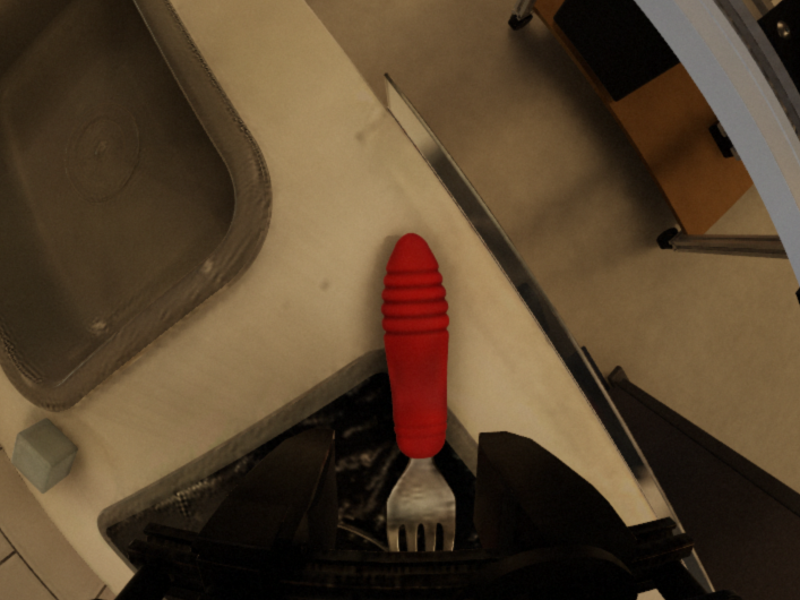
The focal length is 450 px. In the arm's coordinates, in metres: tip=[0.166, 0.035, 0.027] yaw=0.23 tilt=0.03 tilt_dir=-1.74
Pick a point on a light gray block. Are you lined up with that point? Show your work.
Light gray block: at (33, 455)
Where the gripper would land: (408, 413)
Offset right in the image ≈ -0.170 m
Offset up in the image ≈ -0.041 m
Image right, in the arm's axes = (cos(yaw), sin(yaw)) = (cos(0.23), sin(0.23)) = (0.974, 0.228)
Image up, in the arm's axes = (-sin(yaw), cos(yaw)) = (-0.228, 0.974)
Move = offset right · image right + offset up · image up = -0.170 · (0.974, 0.228) + (-0.041) · (-0.228, 0.974) = (-0.156, -0.079) m
Goal = tip + move = (0.166, 0.035) + (-0.156, -0.079) = (0.010, -0.044) m
Distance to move = √((-0.156)² + (-0.079)²) = 0.175 m
Lined up (within 0.02 m)? 0.175 ≥ 0.02, so no
